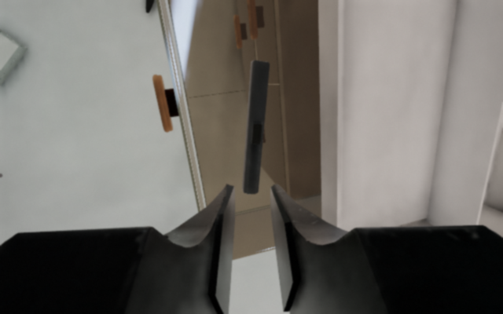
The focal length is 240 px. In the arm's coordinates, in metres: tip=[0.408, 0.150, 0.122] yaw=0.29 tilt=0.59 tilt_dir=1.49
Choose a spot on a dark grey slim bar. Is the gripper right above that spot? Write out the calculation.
Dark grey slim bar: at (259, 111)
Going straight down, the gripper lands at: (232, 154)
Offset right in the image ~ 0.021 m
Offset up in the image ~ 0.035 m
Image right, in the arm's axes = (cos(yaw), sin(yaw)) = (cos(0.29), sin(0.29)) = (0.958, 0.286)
Image up, in the arm's axes = (-sin(yaw), cos(yaw)) = (-0.286, 0.958)
Move = offset right * image right + offset up * image up = 0.021 * (0.958, 0.286) + 0.035 * (-0.286, 0.958) = (0.010, 0.040) m
Goal = tip + move = (0.408, 0.150) + (0.010, 0.040) = (0.418, 0.190) m
Length of the move = sqrt(0.010**2 + 0.040**2) = 0.041 m
Lined up (within 0.02 m)? 0.041 >= 0.02, so no
